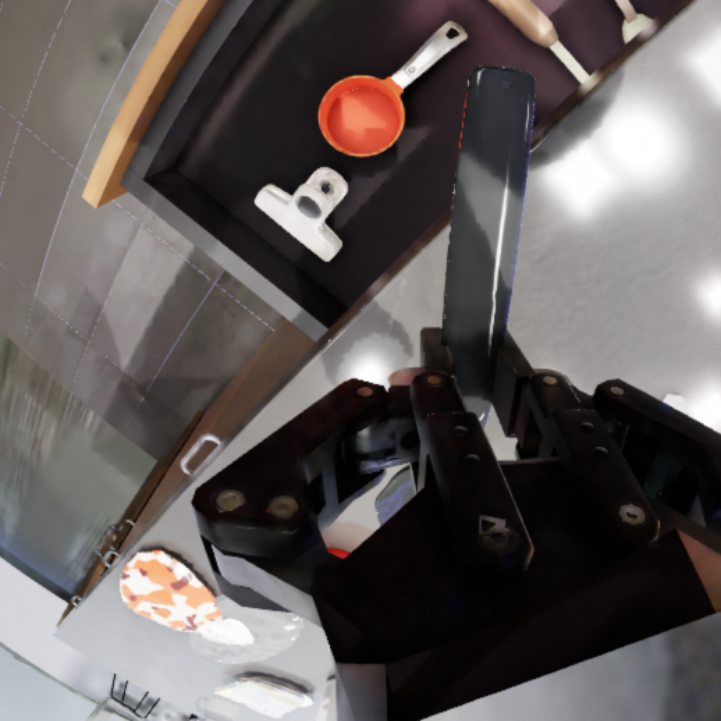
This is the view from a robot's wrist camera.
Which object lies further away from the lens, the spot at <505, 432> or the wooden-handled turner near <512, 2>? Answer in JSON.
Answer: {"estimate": "wooden-handled turner near <512, 2>"}
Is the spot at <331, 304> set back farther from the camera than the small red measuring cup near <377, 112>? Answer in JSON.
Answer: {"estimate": true}
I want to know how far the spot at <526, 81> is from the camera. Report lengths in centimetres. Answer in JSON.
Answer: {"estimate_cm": 10.5}
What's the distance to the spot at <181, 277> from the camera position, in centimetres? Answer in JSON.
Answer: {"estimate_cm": 142.8}
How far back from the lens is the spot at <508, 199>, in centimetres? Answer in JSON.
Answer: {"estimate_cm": 12.6}
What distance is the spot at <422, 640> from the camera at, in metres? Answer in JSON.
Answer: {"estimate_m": 0.059}
